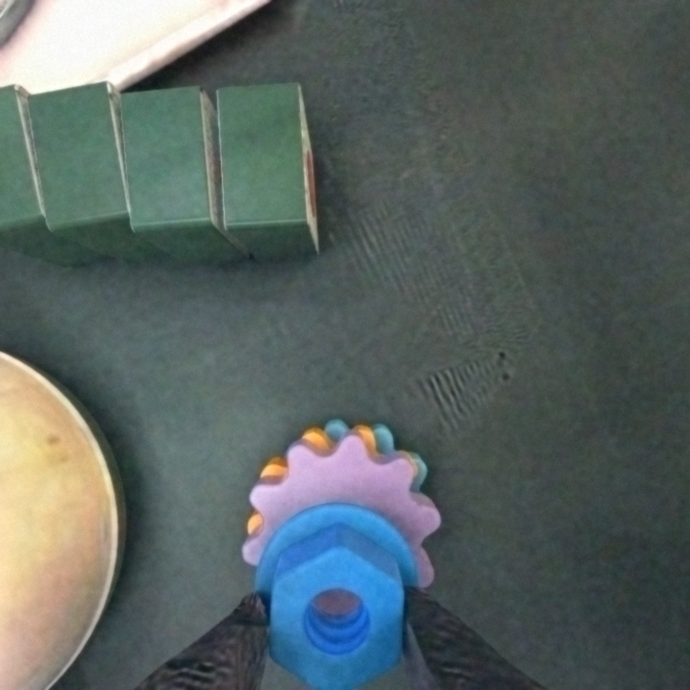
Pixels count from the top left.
point-to-point distance the dark green block seen at [264, 135]–the spot at [379, 420] (cm)	9.1
point-to-point distance the spot at [6, 547]–the spot at [91, 603] (cm)	3.6
point-to-point distance the spot at [93, 147]–the spot at [478, 145] (cm)	11.7
